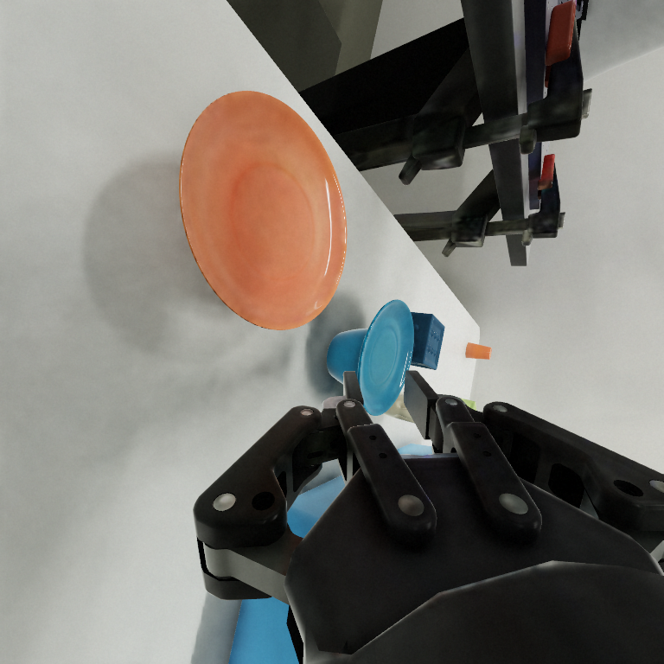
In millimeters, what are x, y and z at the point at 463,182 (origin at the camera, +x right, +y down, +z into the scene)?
(453, -513, 1007)

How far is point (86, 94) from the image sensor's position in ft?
0.364

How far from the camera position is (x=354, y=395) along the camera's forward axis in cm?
13.8

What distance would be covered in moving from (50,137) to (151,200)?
0.116ft

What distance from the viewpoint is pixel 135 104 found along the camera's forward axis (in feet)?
0.406

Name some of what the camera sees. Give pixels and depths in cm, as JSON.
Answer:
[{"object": "orange plate", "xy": [263, 183], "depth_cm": 12.7}, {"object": "blue plate", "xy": [381, 364], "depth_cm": 24.8}]

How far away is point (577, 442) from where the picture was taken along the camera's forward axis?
0.325 feet

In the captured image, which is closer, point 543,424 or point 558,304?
point 543,424

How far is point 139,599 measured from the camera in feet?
0.495

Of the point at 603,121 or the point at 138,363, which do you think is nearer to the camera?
the point at 138,363

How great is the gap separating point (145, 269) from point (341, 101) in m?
0.440

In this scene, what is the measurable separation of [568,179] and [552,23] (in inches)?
32.56

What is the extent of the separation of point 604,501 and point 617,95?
4.051ft

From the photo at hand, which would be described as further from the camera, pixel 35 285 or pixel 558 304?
pixel 558 304

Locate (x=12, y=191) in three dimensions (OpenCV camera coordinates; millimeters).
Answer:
(-108, -48, 99)

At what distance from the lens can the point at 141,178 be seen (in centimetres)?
12.9

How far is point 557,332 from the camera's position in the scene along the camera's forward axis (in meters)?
0.787

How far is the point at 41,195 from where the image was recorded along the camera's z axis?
0.105 metres
